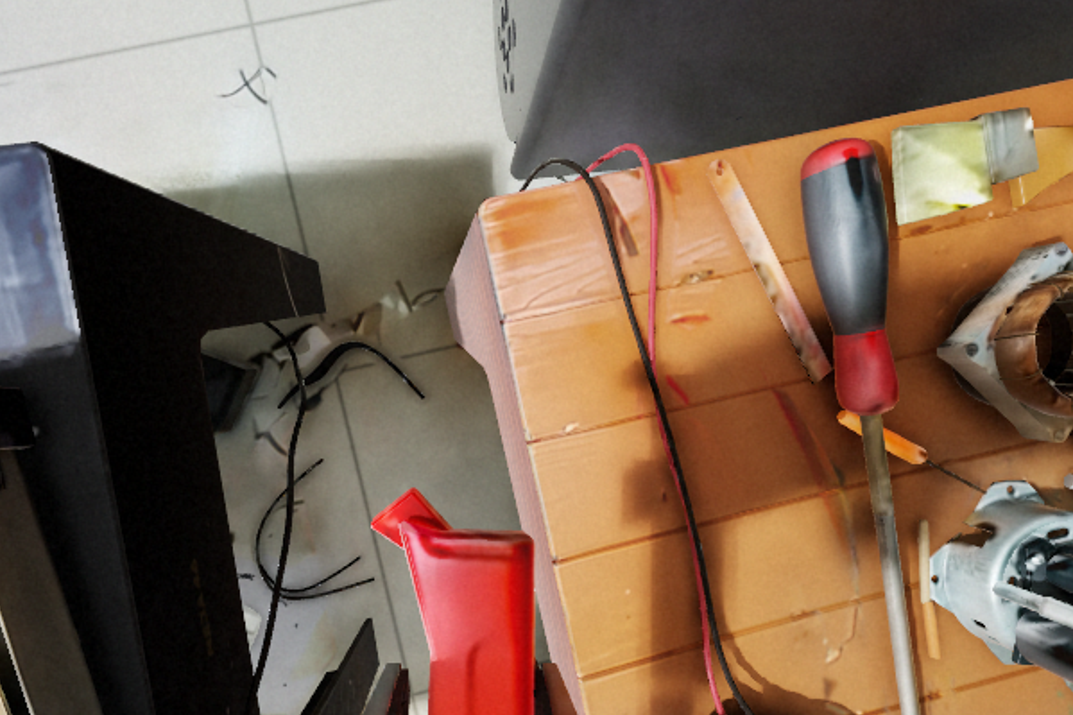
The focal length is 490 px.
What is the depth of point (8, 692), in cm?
20.8
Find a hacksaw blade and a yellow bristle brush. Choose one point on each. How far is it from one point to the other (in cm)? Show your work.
Hacksaw blade: pixel (796, 330), depth: about 23.6 cm
Yellow bristle brush: pixel (1047, 156), depth: about 23.1 cm
Offset in the image plane: about 14.0 cm
Depth offset = 23.6 - 23.1 = 0.5 cm
Total distance = sqrt(offset in the image plane^2 + depth offset^2) = sqrt(14.0^2 + 0.5^2) = 14.0 cm
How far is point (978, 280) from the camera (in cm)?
24.3
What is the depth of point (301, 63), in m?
0.561
